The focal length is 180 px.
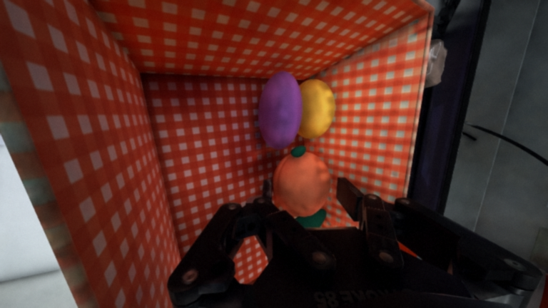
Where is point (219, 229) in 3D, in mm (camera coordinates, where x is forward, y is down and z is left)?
(91, 39, 28)

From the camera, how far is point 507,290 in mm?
68

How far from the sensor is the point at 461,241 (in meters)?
0.080

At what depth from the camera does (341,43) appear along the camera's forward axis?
126 millimetres

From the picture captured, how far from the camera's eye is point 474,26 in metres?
0.168

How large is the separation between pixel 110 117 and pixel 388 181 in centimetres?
17.6

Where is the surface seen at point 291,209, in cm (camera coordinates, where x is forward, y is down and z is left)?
(16.4, 5.2, -1.6)

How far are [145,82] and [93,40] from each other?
0.059 m

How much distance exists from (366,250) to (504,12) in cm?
62.6

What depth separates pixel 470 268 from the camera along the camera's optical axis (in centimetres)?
7.1

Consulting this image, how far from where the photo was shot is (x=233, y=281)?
73mm

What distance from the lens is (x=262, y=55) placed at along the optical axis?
0.395 ft

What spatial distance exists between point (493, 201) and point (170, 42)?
0.621 metres

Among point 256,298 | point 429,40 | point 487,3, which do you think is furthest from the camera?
point 487,3

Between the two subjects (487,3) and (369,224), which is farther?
(487,3)

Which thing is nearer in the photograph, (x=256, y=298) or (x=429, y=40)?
(x=256, y=298)

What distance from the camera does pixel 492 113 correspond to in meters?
0.375
